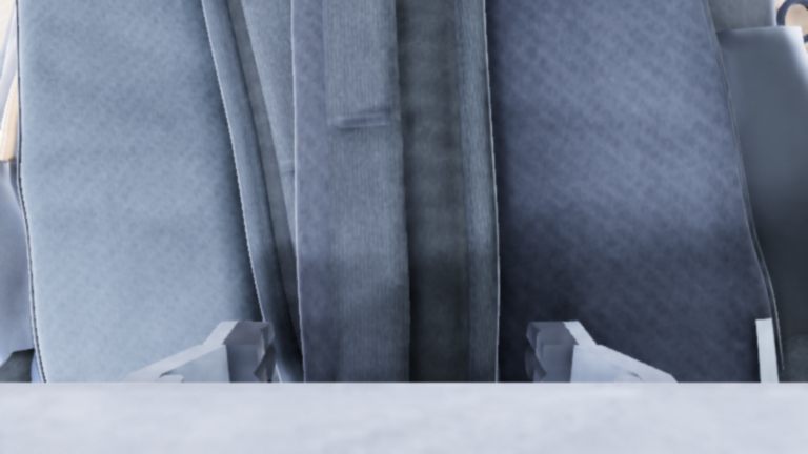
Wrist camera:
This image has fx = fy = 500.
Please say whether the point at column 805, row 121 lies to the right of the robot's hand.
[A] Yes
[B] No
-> A
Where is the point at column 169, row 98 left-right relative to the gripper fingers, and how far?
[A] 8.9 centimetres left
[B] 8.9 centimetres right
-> A
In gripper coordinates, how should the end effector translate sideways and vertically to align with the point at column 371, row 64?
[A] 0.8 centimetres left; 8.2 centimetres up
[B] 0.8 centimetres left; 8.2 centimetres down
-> A
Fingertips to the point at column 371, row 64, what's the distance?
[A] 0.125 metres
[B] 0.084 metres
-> B
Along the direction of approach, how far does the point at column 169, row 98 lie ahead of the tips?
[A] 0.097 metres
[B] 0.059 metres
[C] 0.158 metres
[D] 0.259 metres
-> B
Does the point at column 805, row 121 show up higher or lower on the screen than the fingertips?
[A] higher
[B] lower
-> A
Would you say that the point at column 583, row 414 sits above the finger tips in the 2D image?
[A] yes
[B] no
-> B
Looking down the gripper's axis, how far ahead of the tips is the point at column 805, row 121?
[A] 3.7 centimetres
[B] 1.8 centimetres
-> B
